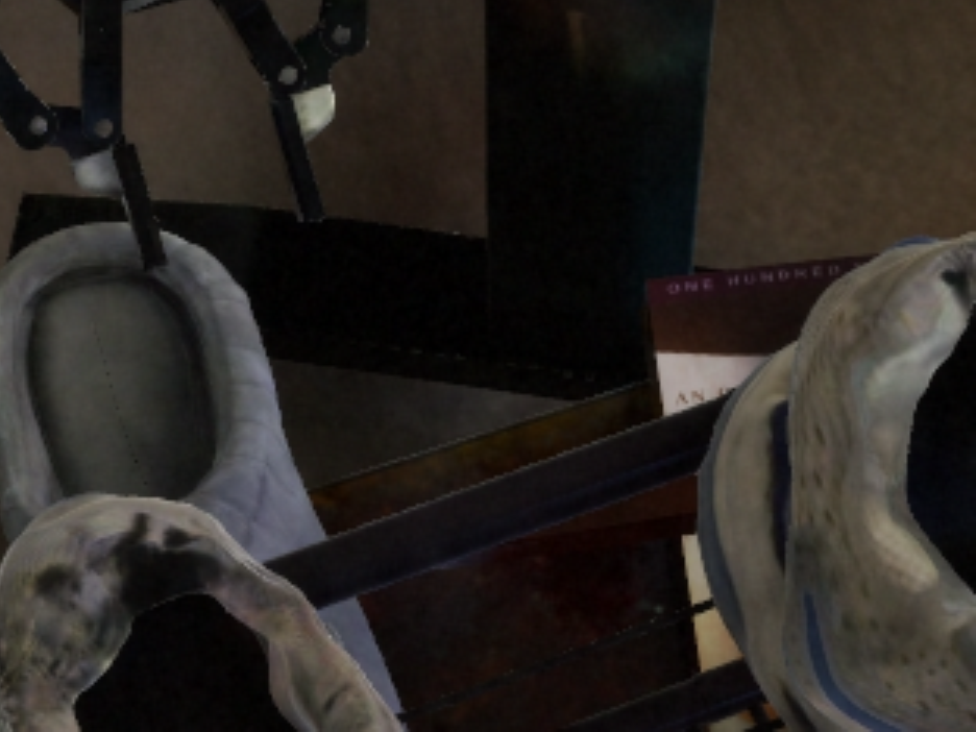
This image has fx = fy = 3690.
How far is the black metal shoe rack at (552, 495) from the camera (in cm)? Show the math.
Real size ≈ 1.4 cm
Edge pixels: (498, 475), (521, 537)
Size in the image = sqrt((521 - 498)^2 + (537 - 475)^2) = 66 px
Distance = focal length * real size / size in the image = 3690 * 1.4 / 66 = 78.3 cm
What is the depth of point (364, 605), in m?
1.14
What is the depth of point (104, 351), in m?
1.16
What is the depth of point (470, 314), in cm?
192.6
